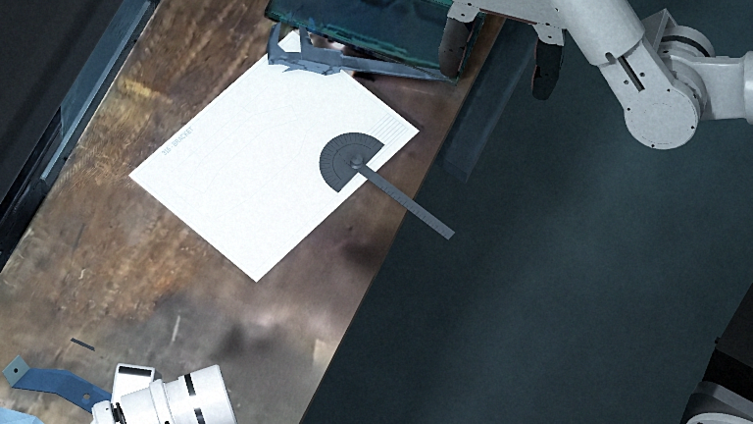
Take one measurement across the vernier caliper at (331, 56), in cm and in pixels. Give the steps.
Physical size ≈ 23.1 cm
Opposite edges: (267, 43), (446, 81)
Apparent size = √((446 - 267)² + (81 - 43)²) = 183 px
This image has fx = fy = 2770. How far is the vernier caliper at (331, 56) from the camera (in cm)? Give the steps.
Depth = focal length · physical size / apparent size = 2770 · 23.1 / 183 = 349.7 cm
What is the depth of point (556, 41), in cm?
332.4
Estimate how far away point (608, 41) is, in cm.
306.7
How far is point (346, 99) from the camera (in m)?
3.49
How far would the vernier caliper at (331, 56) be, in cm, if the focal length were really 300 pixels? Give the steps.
Depth = focal length · physical size / apparent size = 300 · 23.1 / 183 = 37.9 cm
